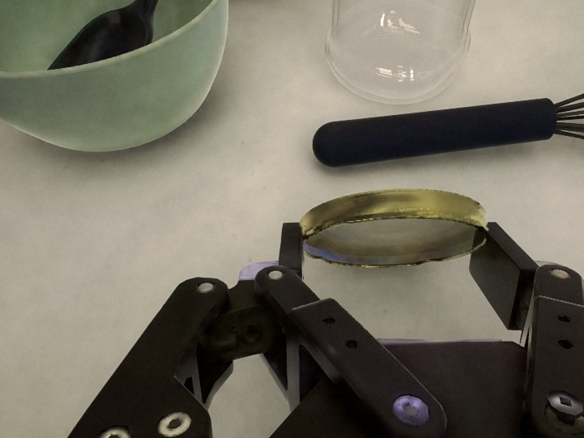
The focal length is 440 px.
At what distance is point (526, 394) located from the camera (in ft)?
0.249

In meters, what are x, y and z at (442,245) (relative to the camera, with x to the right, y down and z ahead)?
(0.062, 0.011, 0.179)

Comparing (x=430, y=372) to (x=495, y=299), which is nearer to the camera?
(x=430, y=372)

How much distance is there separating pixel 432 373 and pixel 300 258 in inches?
2.28

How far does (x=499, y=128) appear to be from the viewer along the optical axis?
21.8 cm

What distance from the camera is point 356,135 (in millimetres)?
223

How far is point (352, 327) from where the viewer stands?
0.304 ft

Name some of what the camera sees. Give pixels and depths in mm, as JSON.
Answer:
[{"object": "whisk", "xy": [463, 121], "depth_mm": 219}, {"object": "gold jar lid", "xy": [419, 225], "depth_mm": 164}]

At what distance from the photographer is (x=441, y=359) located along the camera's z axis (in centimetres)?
9.3

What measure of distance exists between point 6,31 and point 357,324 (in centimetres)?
28.3

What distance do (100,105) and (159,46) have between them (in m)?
0.038

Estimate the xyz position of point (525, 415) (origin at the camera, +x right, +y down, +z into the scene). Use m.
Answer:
(0.039, 0.033, 0.072)

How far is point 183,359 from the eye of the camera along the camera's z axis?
94 millimetres

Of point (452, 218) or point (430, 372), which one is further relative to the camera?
point (452, 218)

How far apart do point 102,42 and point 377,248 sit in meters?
0.206

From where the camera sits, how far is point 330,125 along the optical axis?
228 millimetres

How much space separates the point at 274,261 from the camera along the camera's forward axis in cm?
14.2

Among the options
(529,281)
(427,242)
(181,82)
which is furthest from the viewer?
(181,82)
